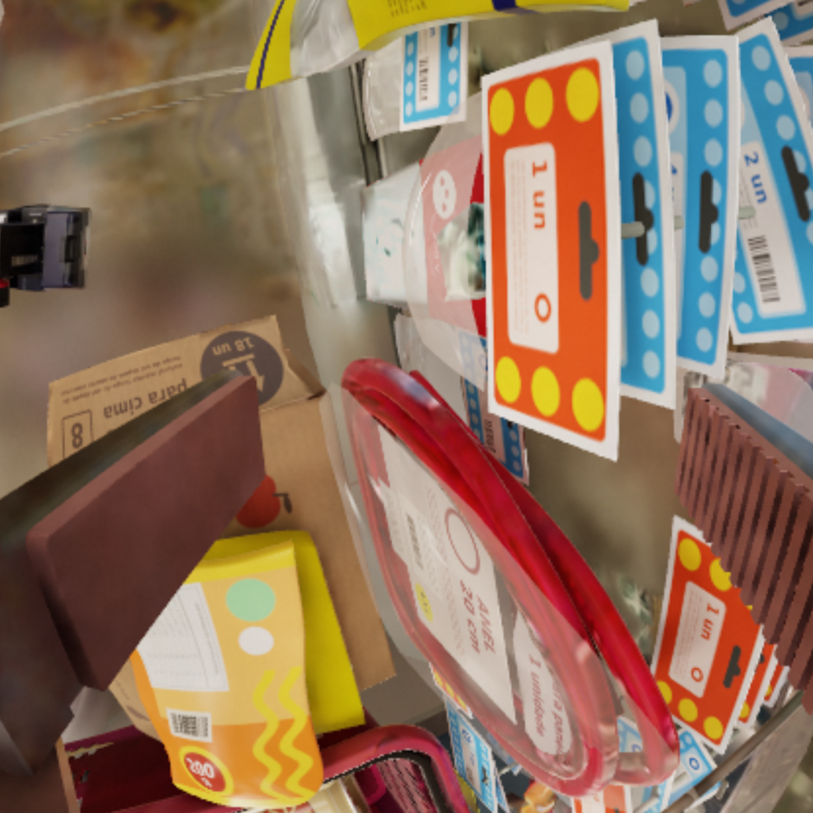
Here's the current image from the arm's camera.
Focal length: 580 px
With the gripper as reference, the red pressure cooker seal at column 573, row 716 sits to the right.
To point right at the orange snack bag at column 210, row 670, I need to shift 14.2 centimeters to the left and 17.9 centimeters down.
Moving straight along its axis, the tool tip reaches the level of the red pressure cooker seal at column 573, row 716 after 2.3 centimeters.
Relative to where the jaws point in the wrist view, the red pressure cooker seal at column 573, row 716 is 10.7 centimeters down.
The gripper, to aim squarely at the spot at pixel column 473, row 420, must move in the image down.
The camera is separated from the orange snack bag at column 210, row 670 by 26.3 centimeters.
